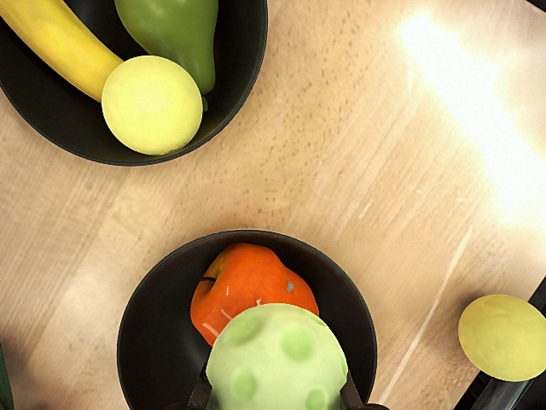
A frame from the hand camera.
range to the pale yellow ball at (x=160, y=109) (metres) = 0.208
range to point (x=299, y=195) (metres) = 0.295
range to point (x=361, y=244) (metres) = 0.298
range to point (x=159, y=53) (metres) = 0.243
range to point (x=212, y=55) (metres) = 0.258
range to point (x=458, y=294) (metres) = 0.301
